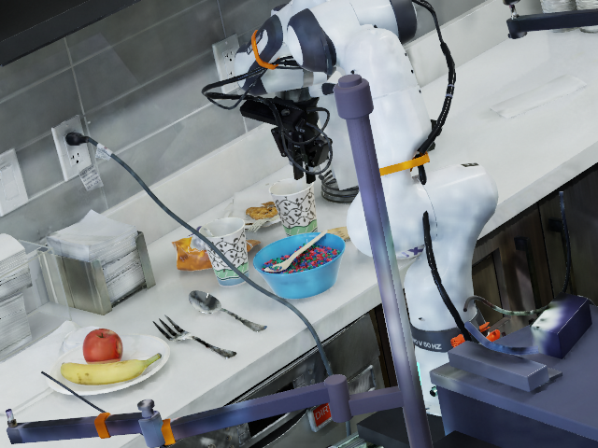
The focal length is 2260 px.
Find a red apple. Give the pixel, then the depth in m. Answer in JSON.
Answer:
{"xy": [104, 345], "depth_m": 4.001}

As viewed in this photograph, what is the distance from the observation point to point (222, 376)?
3934 millimetres

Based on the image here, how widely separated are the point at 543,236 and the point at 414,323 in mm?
881

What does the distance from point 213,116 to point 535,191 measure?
68.9 centimetres

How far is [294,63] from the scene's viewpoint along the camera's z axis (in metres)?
3.949

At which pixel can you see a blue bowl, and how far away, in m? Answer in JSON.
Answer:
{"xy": [288, 284], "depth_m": 4.132}

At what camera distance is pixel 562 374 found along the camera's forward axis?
11.200 ft

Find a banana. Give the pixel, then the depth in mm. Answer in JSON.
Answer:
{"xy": [109, 372], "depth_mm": 3977}

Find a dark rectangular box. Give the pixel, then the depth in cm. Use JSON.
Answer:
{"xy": [576, 312], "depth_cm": 350.5}

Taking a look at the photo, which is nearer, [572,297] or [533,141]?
[572,297]

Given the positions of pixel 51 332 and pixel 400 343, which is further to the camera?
pixel 51 332

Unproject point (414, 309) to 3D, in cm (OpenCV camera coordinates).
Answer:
(18.8, 13.9, 368.0)

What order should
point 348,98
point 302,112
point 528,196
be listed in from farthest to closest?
point 528,196, point 302,112, point 348,98

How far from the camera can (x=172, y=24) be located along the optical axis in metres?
4.528

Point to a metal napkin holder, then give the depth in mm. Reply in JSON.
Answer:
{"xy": [78, 281], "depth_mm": 4278}

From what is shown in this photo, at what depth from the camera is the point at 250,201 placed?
4.576m

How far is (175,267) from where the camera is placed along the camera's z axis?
4.411 meters

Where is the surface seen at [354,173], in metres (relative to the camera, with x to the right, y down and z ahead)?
(0.111, -0.102, 4.510)

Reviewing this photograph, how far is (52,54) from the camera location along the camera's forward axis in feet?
14.176

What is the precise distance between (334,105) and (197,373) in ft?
2.455

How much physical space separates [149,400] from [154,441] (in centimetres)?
6.0

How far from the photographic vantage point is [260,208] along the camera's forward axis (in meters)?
4.542
